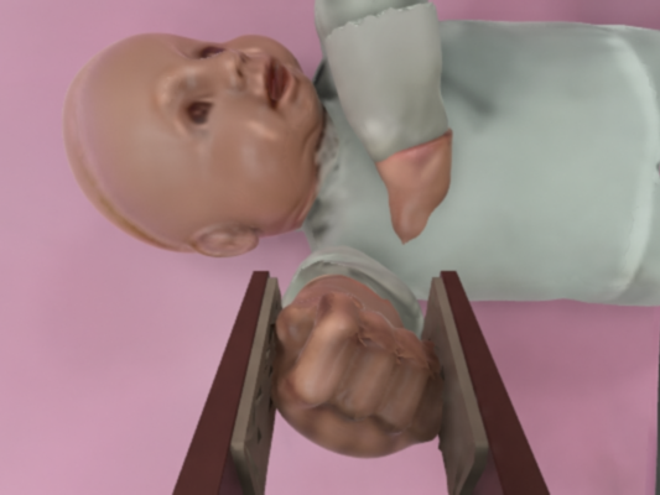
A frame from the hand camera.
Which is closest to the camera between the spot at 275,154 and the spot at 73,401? The spot at 275,154 is closer to the camera.
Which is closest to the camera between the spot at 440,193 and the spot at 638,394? The spot at 440,193 is closer to the camera.
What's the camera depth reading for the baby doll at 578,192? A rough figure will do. It's about 8 inches away.
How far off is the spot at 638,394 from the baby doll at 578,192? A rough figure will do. Looks like 6 inches.
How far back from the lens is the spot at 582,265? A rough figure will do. The spot at 582,265 sits about 8 inches away.
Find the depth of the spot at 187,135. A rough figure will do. About 7 inches from the camera.
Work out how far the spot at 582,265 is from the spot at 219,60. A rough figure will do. Close to 8 inches.
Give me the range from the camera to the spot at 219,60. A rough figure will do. Around 7 inches.
